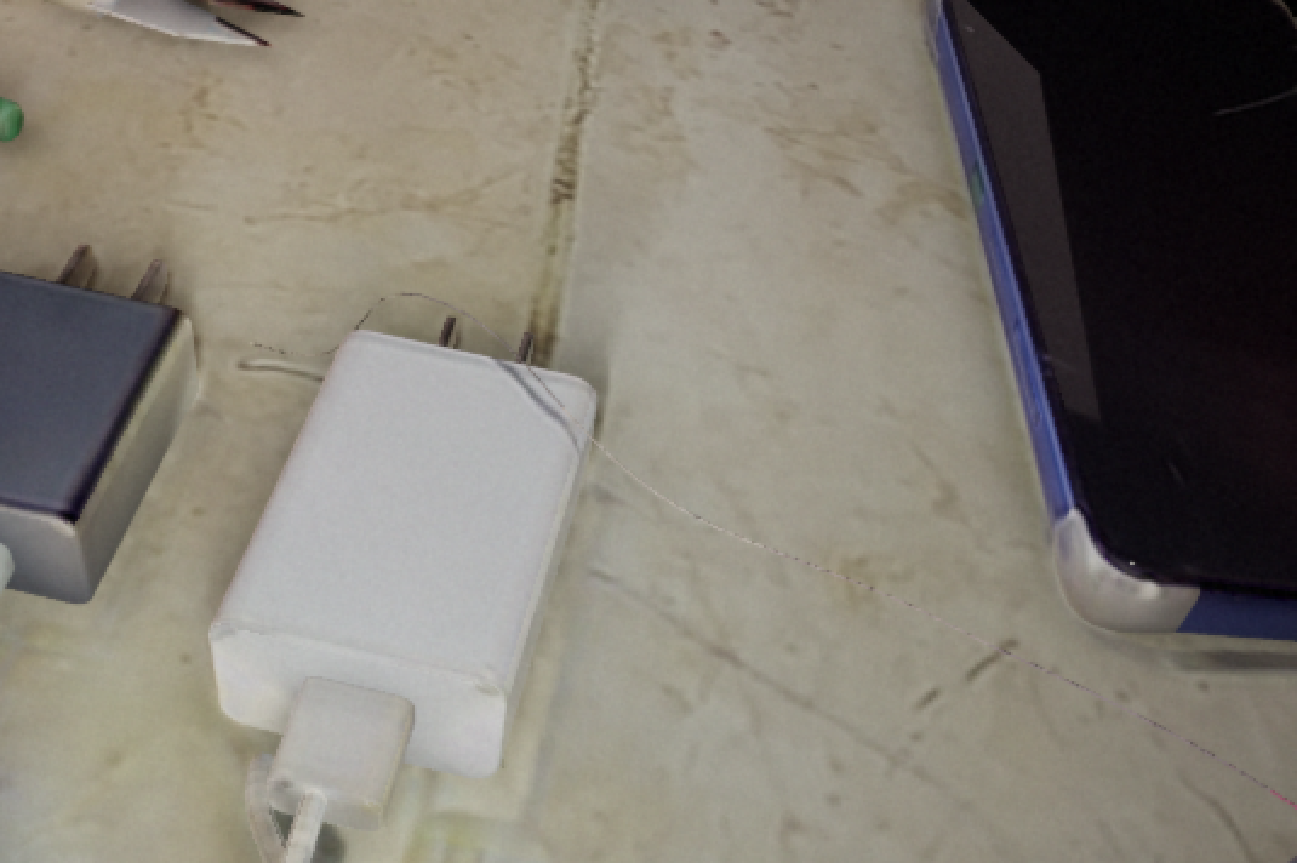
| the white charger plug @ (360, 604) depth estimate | 8 inches |
